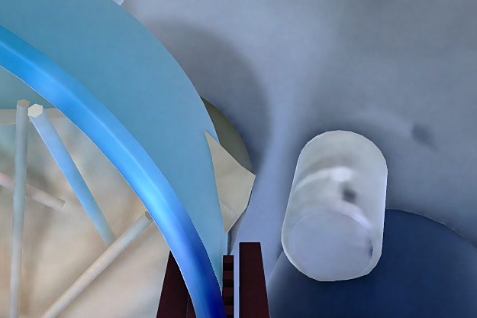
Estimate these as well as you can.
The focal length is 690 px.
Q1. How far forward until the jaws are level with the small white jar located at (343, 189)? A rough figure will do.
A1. Approximately 12 cm.

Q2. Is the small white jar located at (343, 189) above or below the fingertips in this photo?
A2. In the photo, the small white jar located at (343, 189) is above the fingertips.

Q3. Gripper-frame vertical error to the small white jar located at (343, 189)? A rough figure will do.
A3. Move the gripper 7 cm down.

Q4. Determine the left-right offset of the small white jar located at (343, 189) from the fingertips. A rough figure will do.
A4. Probably 5 cm right.

